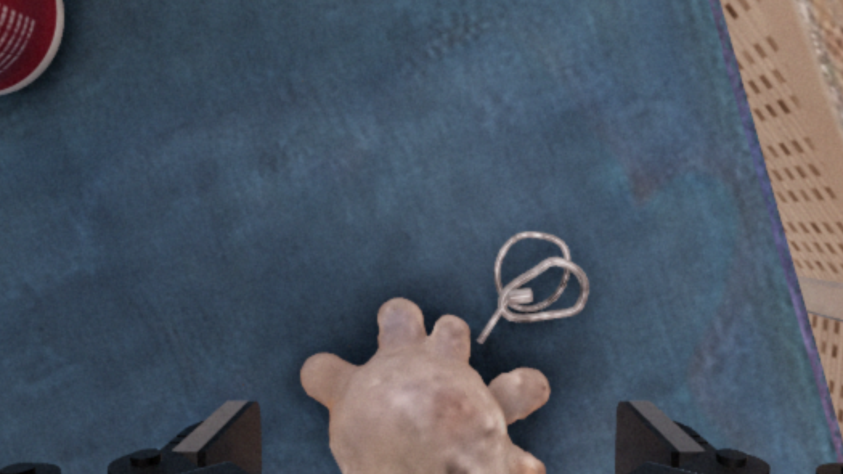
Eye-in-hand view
> Does the end effector need a leftward or rightward shift to align with the beige plush keychain at (390,453)?
Left
> Operator check: point (810,60) left or right of TCP?
Right
> Which do the jaws come closer to, point (44,36) or point (516,315)?
Point (516,315)
